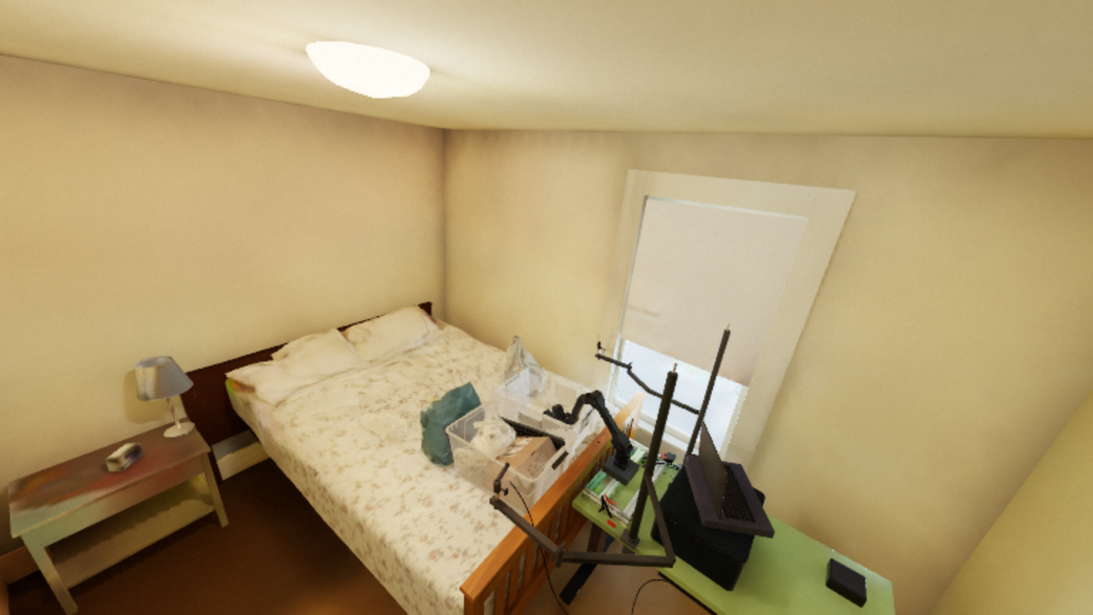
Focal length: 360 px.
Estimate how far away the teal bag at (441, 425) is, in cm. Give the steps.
Real size ≈ 39.6 cm
Opposite edges: (427, 457), (461, 384)
Size in pixels = √((461 - 427)² + (457 - 384)²) = 81 px
Depth = focal length × real size / size in pixels = 360 × 39.6 / 81 = 176.0 cm
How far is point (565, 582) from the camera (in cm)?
208.4
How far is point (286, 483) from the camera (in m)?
2.54
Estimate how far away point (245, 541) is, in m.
2.15
